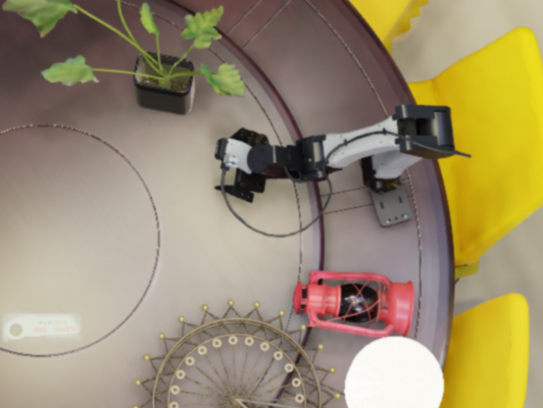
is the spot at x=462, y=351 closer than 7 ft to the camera nope
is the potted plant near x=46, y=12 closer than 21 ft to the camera yep
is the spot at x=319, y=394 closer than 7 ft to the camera nope
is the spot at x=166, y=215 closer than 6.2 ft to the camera nope
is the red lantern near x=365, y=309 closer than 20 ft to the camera yep
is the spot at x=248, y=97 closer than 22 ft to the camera yep
